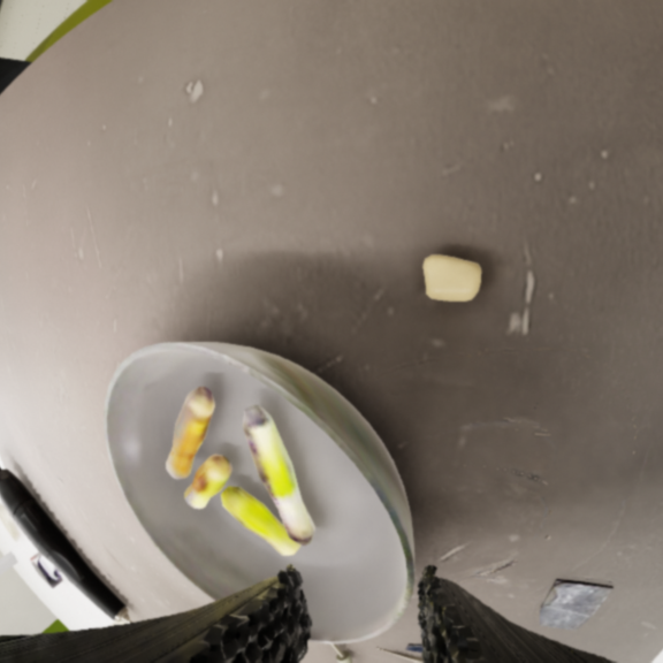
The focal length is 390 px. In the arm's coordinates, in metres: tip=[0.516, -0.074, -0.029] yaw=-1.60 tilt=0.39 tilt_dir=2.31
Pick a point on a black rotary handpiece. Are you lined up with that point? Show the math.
Black rotary handpiece: at (50, 536)
Where the gripper would land: (395, 531)
Offset right in the image ≈ -0.274 m
Offset up in the image ≈ -0.131 m
Image right, in the arm's axes = (cos(yaw), sin(yaw)) = (cos(-1.60), sin(-1.60)) = (-0.029, -1.000)
Image up, in the arm's axes = (-sin(yaw), cos(yaw)) = (1.000, -0.029)
Move = offset right * image right + offset up * image up = -0.274 * (-0.029, -1.000) + (-0.131) * (1.000, -0.029) = (-0.123, 0.278) m
New position = tip + move = (0.516, -0.074) + (-0.123, 0.278) = (0.393, 0.204) m
Length of the move = sqrt((-0.123)^2 + 0.278^2) = 0.304 m
Lined up (within 0.02 m)? 0.304 >= 0.02, so no
